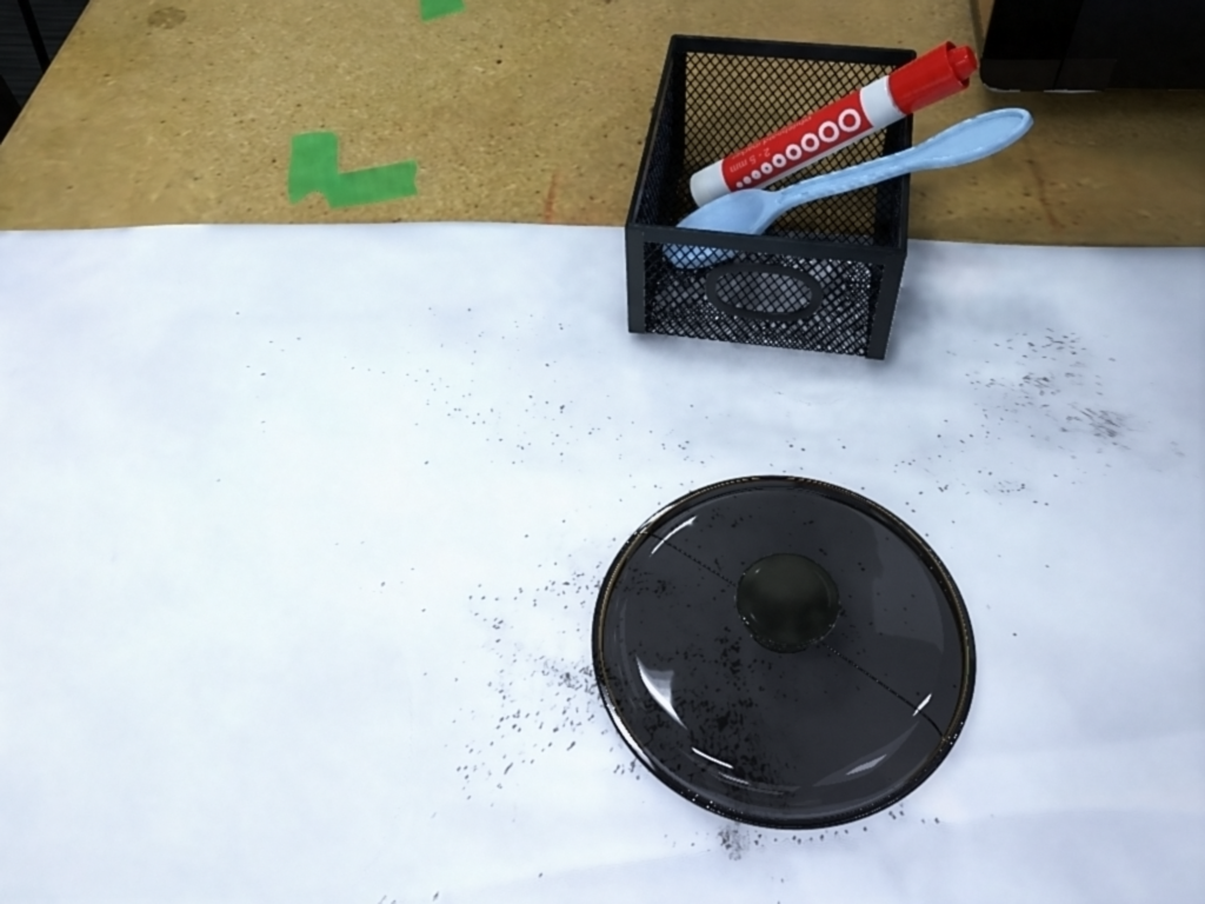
The estimated distance from the red marker @ (841, 119) to the light blue spoon @ (958, 150) is 5.1 centimetres.
The real width of the black pot lid is about 12.1 centimetres.
The black box is at a depth of 46.0 centimetres.
The Euclidean distance from the black box @ (654, 215) to the black pot lid @ (860, 655) measures 21.1 centimetres.
